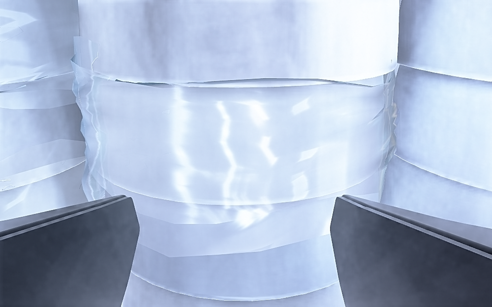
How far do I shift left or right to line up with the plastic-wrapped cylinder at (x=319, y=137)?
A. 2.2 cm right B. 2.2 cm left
A.

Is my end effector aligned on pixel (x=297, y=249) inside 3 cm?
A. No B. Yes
A.

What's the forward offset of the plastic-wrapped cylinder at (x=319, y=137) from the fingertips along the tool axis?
2.5 cm.

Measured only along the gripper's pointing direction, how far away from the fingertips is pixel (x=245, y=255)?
1.6 cm.

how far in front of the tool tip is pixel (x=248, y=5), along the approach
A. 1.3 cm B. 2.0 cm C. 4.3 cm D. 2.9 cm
C.

